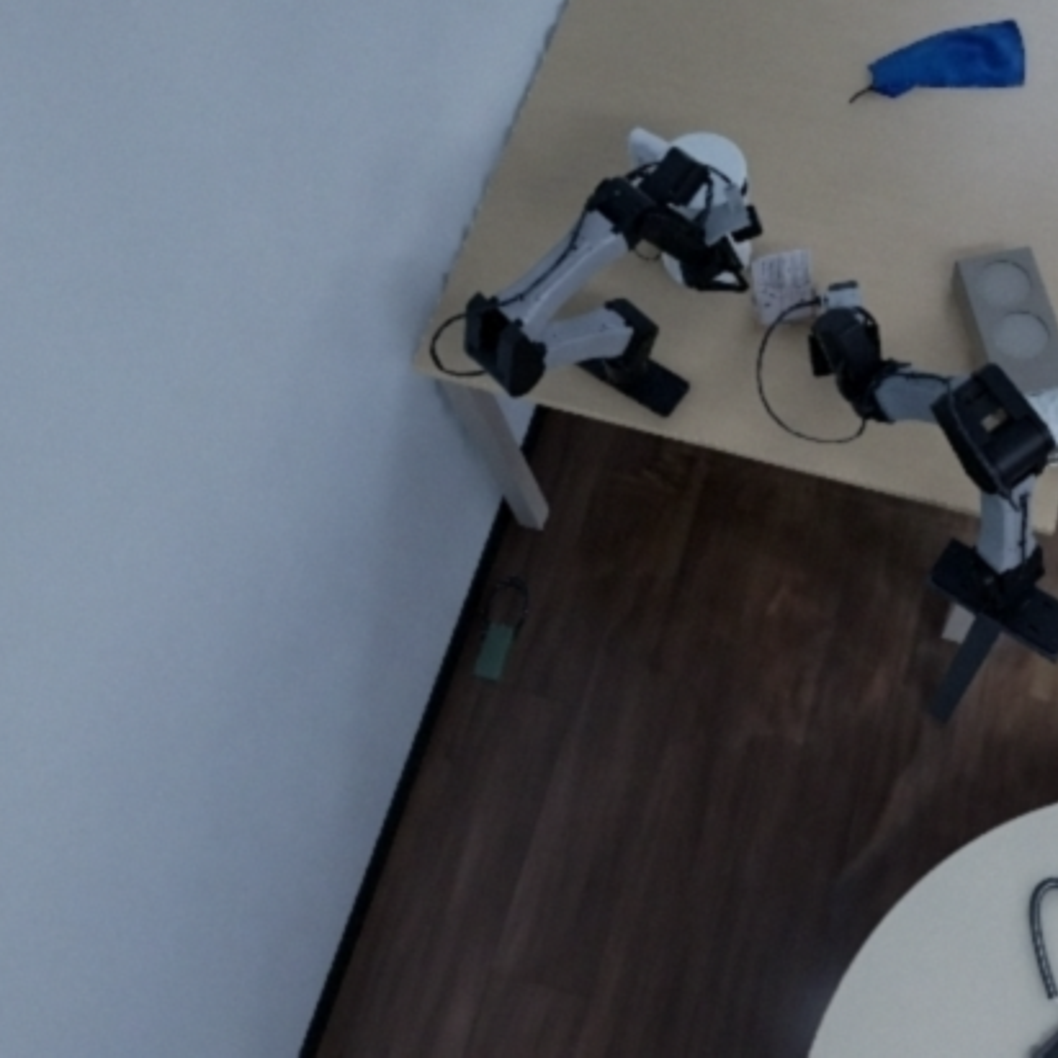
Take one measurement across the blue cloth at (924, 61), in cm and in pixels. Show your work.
Real span: about 27.1 cm
Edge pixels: (867, 67), (1024, 52)
Span in pixels = sqrt((1024 - 867)^2 + (67 - 52)^2) = 158 px
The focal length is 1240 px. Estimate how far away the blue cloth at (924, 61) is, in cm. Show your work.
Distance from the camera = focal length * real span / span in pixels = 1240 * 27.1 / 158 = 212.7 cm
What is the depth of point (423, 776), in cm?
244.7
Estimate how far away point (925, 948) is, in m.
1.573
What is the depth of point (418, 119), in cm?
183.2
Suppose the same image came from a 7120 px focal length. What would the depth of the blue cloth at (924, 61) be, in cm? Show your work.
Distance from the camera = focal length * real span / span in pixels = 7120 * 27.1 / 158 = 1221.2 cm
